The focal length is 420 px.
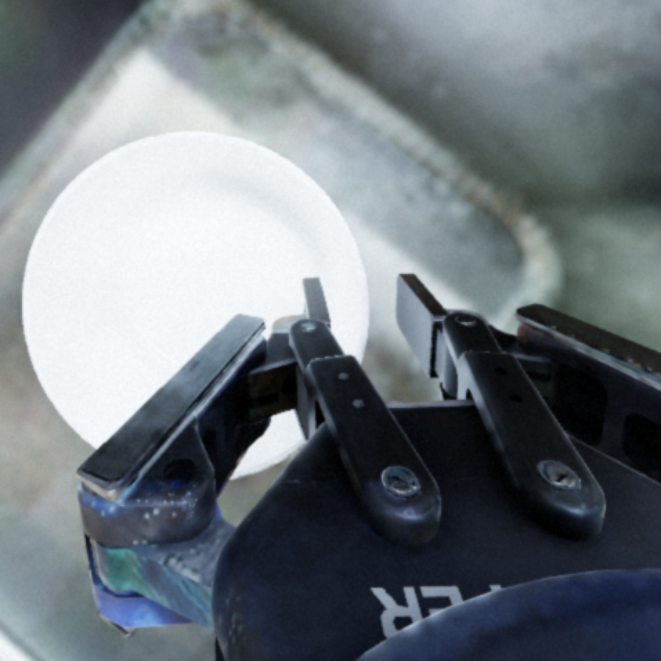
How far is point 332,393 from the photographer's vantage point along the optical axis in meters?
0.096

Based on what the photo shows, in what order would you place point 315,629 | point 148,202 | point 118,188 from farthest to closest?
point 148,202, point 118,188, point 315,629

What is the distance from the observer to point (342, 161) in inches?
8.35

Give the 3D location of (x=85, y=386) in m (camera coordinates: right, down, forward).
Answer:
(-0.112, 0.019, 0.191)

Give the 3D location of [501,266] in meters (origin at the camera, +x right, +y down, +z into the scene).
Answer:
(0.089, -0.043, 0.237)

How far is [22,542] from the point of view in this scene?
10.28 inches

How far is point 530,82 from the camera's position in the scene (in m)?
0.123

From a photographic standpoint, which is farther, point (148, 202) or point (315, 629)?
point (148, 202)

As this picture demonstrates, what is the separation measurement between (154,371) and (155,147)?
12.1 cm

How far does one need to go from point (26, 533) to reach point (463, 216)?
0.980 ft

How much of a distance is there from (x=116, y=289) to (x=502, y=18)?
20.7 centimetres

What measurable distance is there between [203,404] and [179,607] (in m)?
0.032

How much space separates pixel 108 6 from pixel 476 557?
0.234 metres

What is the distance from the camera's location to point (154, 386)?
0.221 meters

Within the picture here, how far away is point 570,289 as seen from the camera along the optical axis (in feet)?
0.726

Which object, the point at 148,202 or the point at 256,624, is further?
the point at 148,202

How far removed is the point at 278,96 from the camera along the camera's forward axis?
0.647 ft

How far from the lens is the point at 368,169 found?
0.215 metres

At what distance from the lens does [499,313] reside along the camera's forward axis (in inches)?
9.62

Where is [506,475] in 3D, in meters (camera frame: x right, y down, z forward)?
(0.028, 0.020, 0.088)

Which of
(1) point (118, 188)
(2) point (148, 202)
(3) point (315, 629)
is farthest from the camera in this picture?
(2) point (148, 202)

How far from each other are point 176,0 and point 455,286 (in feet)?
0.716
